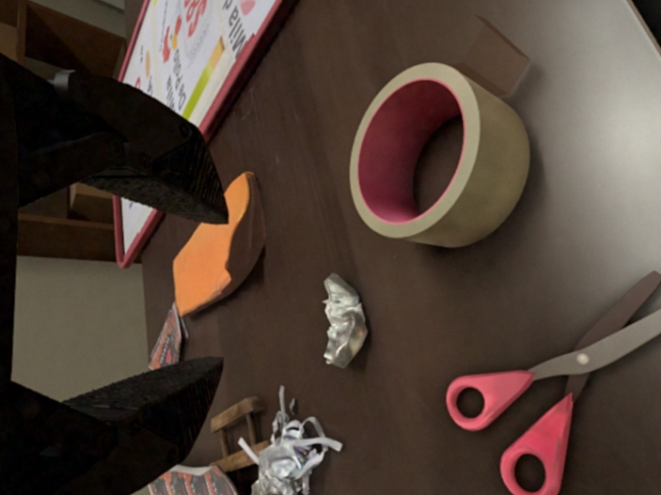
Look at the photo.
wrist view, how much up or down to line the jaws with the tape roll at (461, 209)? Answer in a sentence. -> Offset is 4.0 cm up.
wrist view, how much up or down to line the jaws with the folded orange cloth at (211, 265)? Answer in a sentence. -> Offset is 3.0 cm up.
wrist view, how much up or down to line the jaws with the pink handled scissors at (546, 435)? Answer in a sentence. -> Offset is 7.1 cm down.
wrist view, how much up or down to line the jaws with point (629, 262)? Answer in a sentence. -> Offset is 1.3 cm up.
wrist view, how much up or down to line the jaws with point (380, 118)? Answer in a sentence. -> Offset is 10.3 cm up.
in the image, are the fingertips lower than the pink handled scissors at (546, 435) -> No.
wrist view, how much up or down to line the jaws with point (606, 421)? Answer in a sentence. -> Offset is 6.1 cm down.
